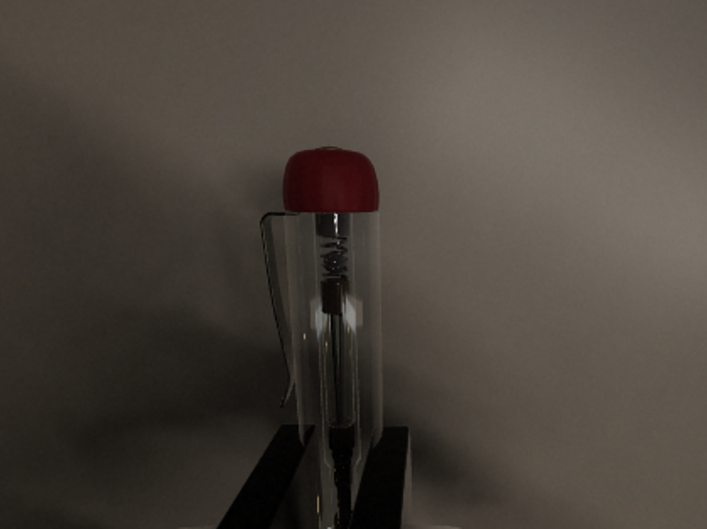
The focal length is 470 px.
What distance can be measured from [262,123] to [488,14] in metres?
0.063

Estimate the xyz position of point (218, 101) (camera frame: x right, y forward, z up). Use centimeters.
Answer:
(-3.3, 13.2, 4.1)

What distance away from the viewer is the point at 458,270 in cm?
12.9

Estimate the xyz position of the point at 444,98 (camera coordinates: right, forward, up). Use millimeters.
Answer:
(24, 123, 42)

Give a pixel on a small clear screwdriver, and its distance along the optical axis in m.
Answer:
(331, 226), 0.072 m

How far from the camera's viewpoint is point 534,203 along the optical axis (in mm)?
123

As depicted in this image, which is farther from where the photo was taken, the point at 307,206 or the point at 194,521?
the point at 194,521

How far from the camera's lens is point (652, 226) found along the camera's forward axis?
0.118m

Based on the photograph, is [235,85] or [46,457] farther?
[46,457]

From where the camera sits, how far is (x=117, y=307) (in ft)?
0.478

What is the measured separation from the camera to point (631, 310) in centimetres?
12.2

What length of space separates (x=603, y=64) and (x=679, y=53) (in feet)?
0.062

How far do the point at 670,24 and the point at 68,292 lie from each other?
0.574 ft

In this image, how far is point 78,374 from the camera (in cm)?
15.1

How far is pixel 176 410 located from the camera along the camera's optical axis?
14.8 centimetres

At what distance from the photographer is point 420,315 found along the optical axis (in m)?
0.132

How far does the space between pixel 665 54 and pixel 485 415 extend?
0.107m

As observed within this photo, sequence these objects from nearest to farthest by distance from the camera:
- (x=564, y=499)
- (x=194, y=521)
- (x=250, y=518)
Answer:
(x=250, y=518) < (x=564, y=499) < (x=194, y=521)
